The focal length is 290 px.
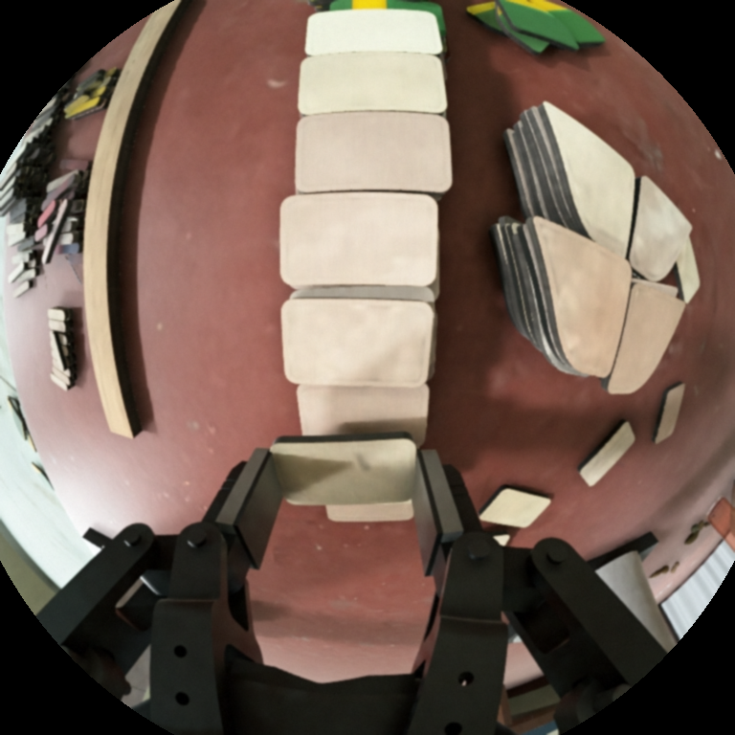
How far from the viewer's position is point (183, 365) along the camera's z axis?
0.414 feet

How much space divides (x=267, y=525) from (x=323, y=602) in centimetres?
21.7

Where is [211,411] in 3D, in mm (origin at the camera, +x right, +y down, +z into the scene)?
(-83, 23, 135)

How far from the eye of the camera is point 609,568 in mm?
169

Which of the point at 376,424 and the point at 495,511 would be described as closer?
the point at 376,424

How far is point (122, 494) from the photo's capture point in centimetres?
17.0

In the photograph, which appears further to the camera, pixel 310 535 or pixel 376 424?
pixel 310 535

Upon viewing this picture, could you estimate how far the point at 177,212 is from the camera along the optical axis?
0.100 metres

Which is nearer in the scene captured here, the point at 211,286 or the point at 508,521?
the point at 211,286

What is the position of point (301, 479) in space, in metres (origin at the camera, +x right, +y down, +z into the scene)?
(-0.023, 0.039, 0.092)

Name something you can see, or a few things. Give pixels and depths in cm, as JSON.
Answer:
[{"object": "cream wedge", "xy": [589, 180], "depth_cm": 5.8}, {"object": "light wooden strip", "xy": [95, 253], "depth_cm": 9.4}]

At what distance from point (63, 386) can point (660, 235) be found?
0.350 metres

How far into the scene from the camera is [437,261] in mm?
90

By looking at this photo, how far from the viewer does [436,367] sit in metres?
0.124

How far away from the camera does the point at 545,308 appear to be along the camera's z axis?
0.074 meters

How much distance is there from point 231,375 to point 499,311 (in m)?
0.128

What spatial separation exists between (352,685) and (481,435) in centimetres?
12.8

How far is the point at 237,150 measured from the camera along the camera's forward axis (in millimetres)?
92
